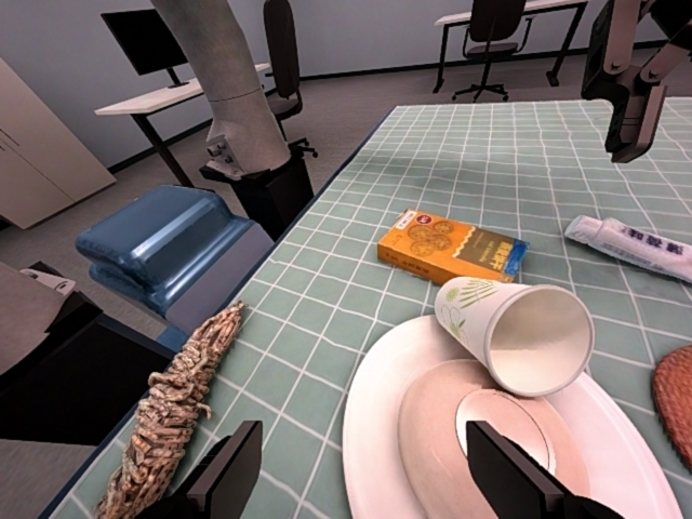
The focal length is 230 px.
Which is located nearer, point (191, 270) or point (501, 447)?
point (501, 447)

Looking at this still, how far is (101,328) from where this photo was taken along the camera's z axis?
0.32 meters

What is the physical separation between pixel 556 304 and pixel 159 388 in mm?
321

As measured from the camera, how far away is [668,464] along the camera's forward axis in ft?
0.51

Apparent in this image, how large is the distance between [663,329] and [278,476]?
1.189 ft

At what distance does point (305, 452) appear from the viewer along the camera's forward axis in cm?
18.6

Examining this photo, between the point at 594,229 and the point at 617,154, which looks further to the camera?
the point at 594,229

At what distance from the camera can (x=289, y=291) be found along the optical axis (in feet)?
0.98

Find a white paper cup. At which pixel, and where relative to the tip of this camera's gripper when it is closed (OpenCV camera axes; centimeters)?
[530, 343], offset (13.6, -1.2, 7.6)

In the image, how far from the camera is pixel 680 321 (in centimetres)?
21.2

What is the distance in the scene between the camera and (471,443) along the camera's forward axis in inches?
3.58

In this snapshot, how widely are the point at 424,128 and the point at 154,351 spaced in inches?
30.28

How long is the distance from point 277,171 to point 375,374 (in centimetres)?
48.8

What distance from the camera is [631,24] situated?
137 millimetres

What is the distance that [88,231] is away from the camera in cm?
42.3

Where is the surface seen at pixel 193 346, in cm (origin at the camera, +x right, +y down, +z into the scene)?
(-15.3, 8.7, 22.8)

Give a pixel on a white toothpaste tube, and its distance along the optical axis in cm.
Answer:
(657, 253), 23.8 cm

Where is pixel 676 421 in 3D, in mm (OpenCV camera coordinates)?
(236, 116, 163)

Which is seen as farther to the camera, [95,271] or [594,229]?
[95,271]
